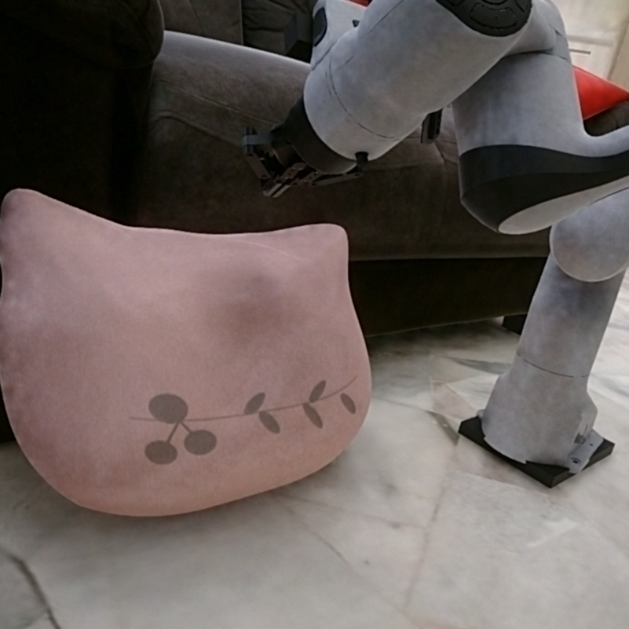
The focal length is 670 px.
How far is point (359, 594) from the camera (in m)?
0.670
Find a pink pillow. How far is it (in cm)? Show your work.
Position in the image: (177, 322)
Endpoints: (160, 515), (192, 233)
Span in the image = √((192 − 160)² + (515 − 233)²) = 284 px
Physical span ≈ 29.4 cm
Depth = focal length × physical span / span in the image = 670 × 29.4 / 284 = 69.4 cm
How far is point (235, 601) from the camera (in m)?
0.626
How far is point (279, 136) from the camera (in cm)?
59.2
